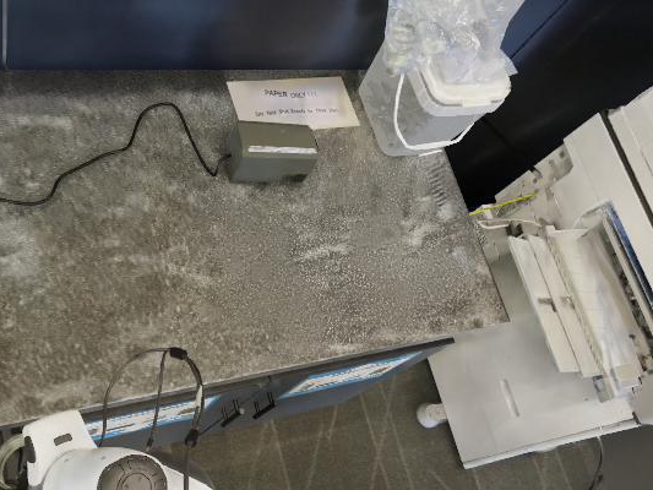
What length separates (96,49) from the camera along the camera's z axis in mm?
1271

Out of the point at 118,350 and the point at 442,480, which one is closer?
the point at 118,350

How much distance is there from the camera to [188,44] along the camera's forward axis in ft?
4.374

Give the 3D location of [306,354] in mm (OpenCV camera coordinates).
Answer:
(-35, 195, 1253)

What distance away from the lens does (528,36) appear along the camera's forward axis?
1.664m

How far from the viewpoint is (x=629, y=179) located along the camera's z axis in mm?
1557

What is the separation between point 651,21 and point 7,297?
63.00 inches

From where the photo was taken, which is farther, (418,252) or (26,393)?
(418,252)

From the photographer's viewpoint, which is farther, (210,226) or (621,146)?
(621,146)

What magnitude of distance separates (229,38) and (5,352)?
0.701 meters

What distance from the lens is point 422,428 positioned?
225.5cm

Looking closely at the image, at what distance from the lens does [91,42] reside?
4.097 feet

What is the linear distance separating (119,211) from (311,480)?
115.4cm

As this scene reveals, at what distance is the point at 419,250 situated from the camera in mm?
1445

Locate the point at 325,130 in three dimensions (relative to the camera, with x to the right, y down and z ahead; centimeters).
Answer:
(-0.3, -24.0, 147.8)

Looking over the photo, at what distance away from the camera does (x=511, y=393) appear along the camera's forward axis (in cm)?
198.4

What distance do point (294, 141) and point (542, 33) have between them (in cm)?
73.8

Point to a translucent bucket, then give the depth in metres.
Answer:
[396, 116], 1.398 metres
